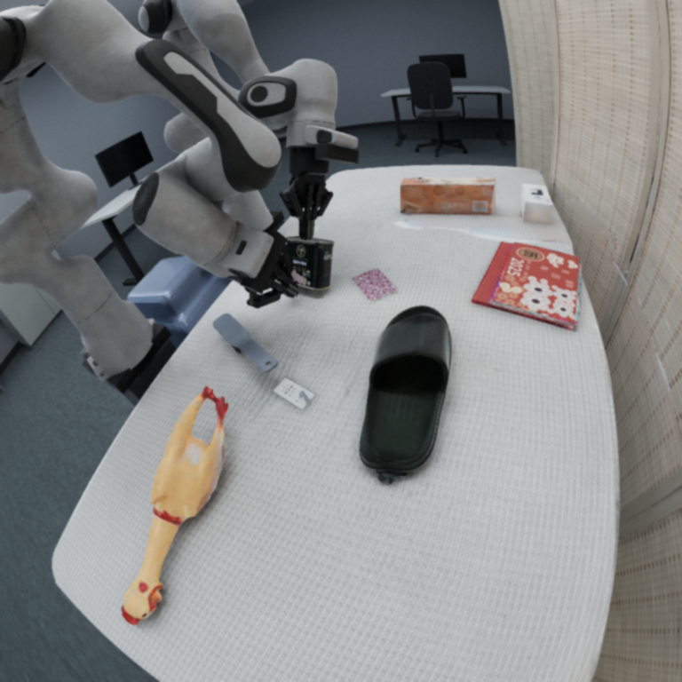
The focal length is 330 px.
Operator: Depth reading at the rubber chicken @ column 175, row 489 (centimeters)?
Robot: 34.0 centimeters
Operator: Relative to the black slipper @ column 396, row 367, how far back does the white box @ column 538, row 195 sit (centimeters)?
Robot: 20.9 centimeters
Operator: How far is the gray brush @ column 228, row 326 from me, looking through this camera (centimeters)?
Robot: 58.7 centimeters
Operator: Can you tell if the red calendar @ column 548, row 291 is closer to the camera than the long box @ column 483, row 196?
Robot: yep
Operator: how far is the red calendar @ column 548, row 291 from the black slipper @ column 396, row 367 in real life
Use centimeters.
Robot: 31.2 centimeters
